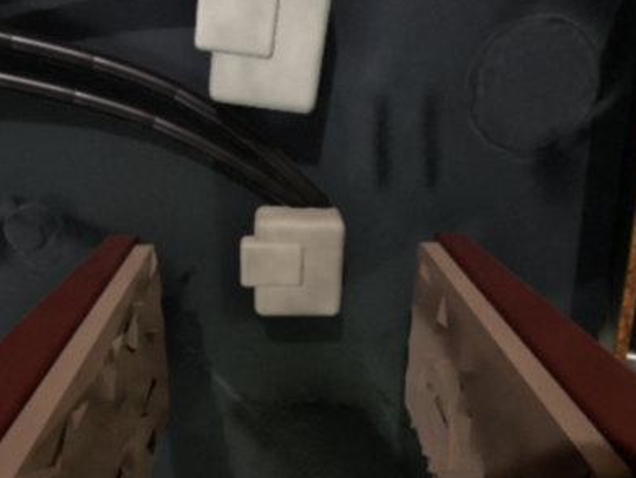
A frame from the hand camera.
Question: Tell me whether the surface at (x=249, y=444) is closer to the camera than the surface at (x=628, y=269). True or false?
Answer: False

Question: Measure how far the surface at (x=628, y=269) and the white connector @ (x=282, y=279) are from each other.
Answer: 40 millimeters

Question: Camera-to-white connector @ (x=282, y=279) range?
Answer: 71 millimeters

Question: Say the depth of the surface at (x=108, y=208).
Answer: 76 millimeters

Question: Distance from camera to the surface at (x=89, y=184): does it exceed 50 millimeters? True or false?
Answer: True

